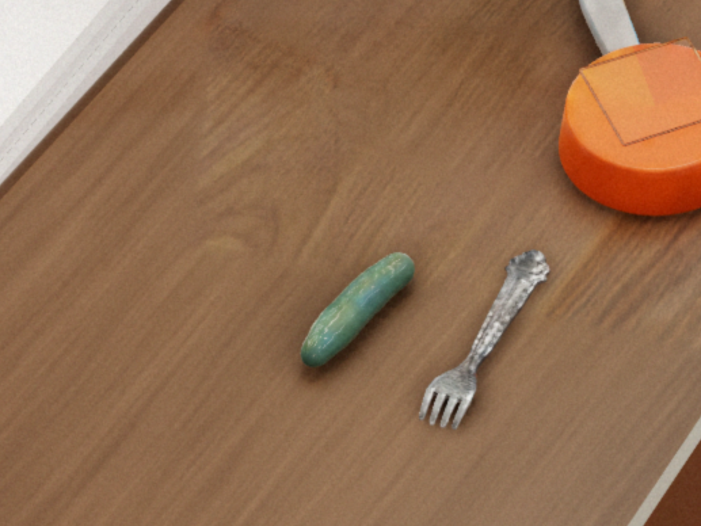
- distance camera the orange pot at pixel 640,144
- 8.3 feet
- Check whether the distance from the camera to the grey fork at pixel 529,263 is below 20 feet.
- yep
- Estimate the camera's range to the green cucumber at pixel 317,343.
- 8.2 feet
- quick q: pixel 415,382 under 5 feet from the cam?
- nope
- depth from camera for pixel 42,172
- 8.5 feet
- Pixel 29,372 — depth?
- 8.2 feet
